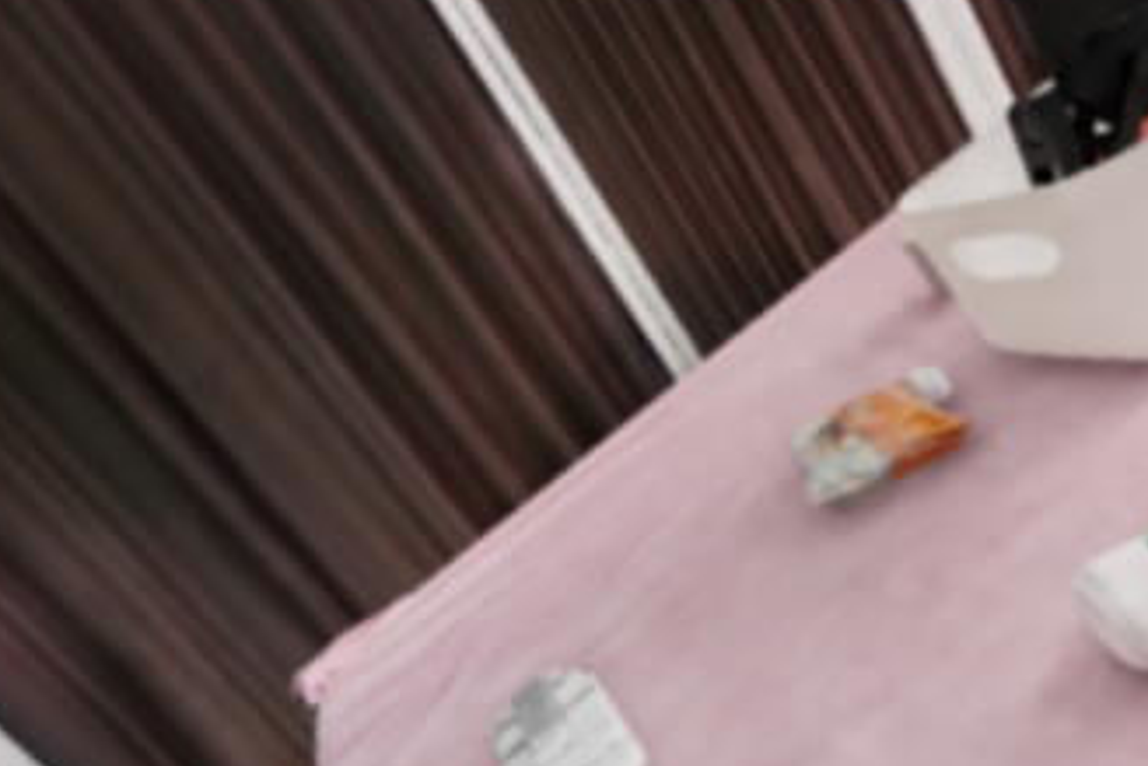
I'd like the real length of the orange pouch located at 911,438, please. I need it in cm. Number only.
8.0

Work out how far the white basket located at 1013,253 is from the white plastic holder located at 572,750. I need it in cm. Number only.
39.2

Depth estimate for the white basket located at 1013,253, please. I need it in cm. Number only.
51.9

